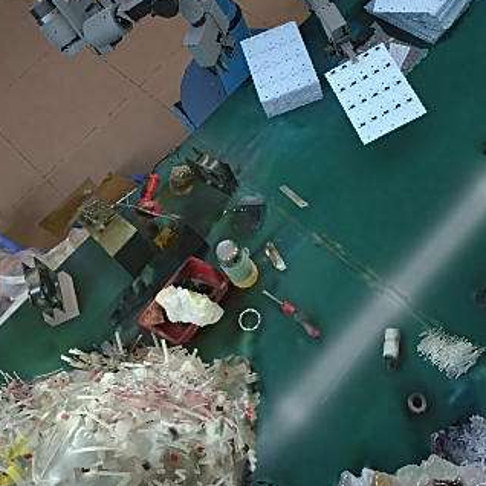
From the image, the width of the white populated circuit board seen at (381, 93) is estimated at 17 centimeters.
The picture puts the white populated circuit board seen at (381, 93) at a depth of 169 centimeters.
